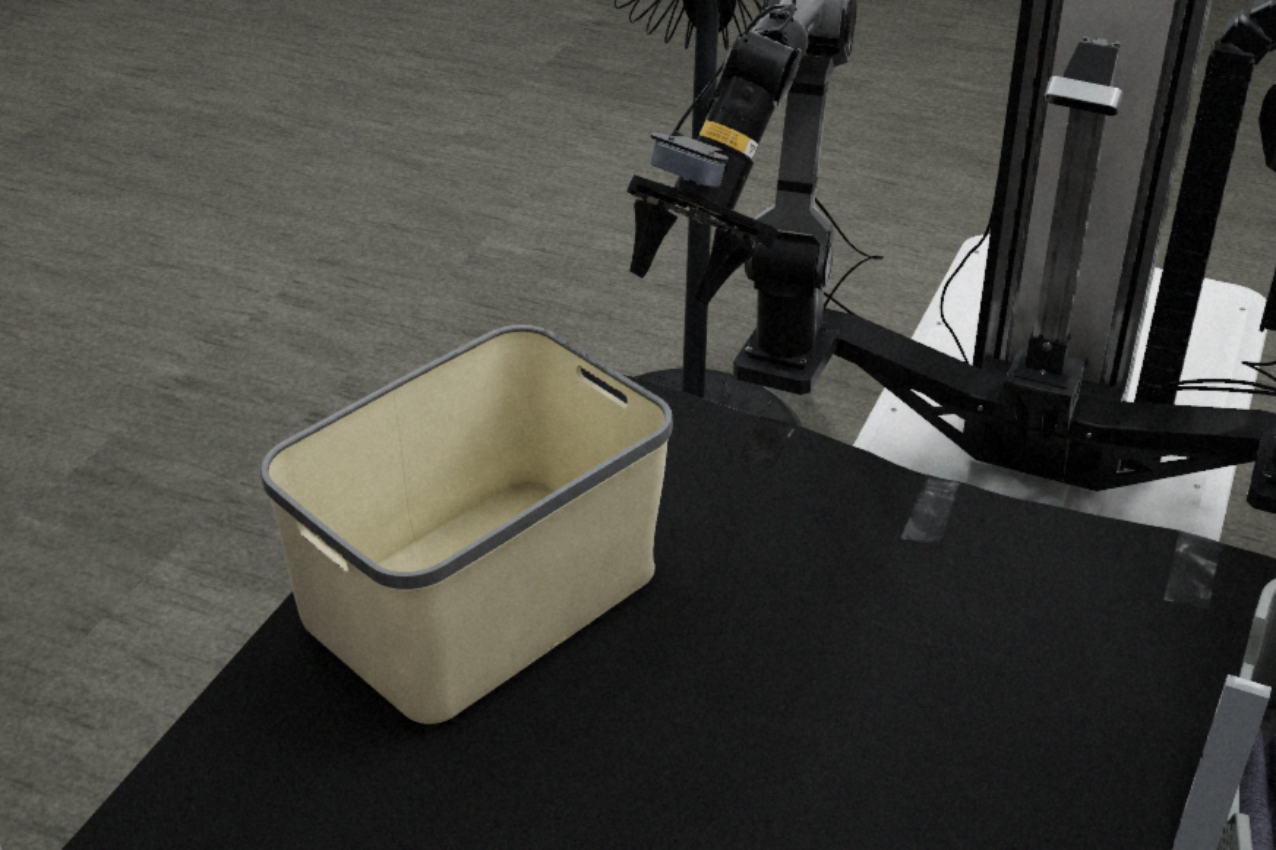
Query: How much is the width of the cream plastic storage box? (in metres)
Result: 0.40
